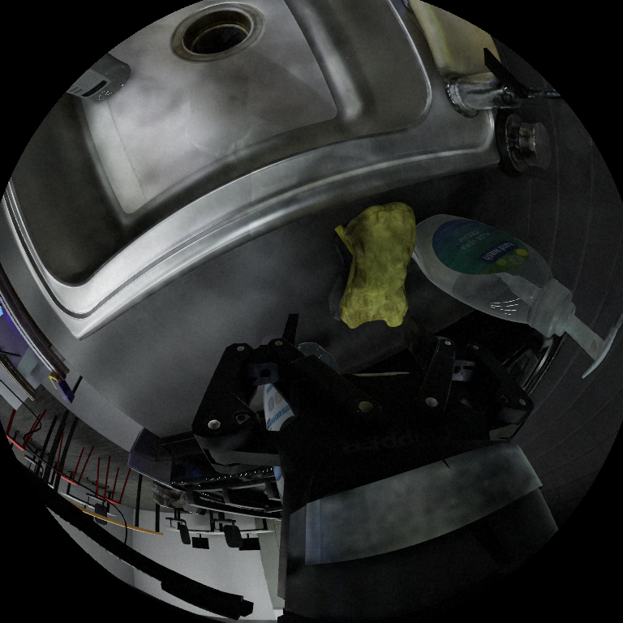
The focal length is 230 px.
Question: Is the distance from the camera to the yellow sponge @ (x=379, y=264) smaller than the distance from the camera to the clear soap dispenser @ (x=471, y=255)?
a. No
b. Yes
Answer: a.

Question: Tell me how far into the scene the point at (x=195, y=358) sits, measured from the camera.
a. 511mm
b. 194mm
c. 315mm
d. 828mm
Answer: b.

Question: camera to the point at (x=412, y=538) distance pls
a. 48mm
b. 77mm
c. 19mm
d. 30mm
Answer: c.

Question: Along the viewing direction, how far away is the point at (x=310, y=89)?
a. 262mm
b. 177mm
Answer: b.

